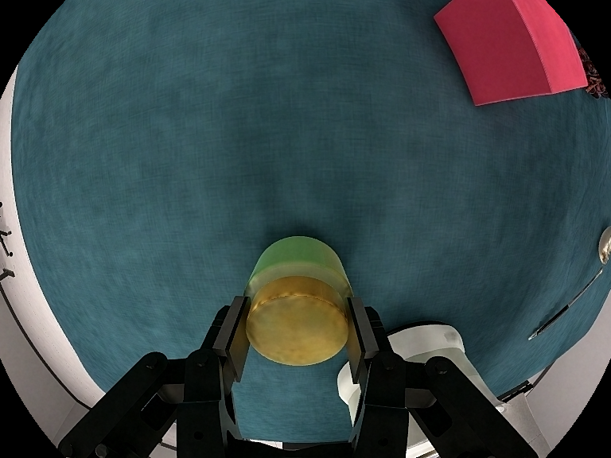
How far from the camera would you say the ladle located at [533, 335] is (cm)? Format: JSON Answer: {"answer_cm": 19.6}
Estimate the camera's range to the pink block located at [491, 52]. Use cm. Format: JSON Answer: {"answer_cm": 7.1}
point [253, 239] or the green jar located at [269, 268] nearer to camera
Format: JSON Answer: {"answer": "green jar located at [269, 268]"}
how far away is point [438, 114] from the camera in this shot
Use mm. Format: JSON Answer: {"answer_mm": 119}
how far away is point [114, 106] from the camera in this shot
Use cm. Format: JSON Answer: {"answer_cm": 11.1}
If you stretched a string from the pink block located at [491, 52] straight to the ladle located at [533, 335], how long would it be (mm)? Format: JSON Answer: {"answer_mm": 378}
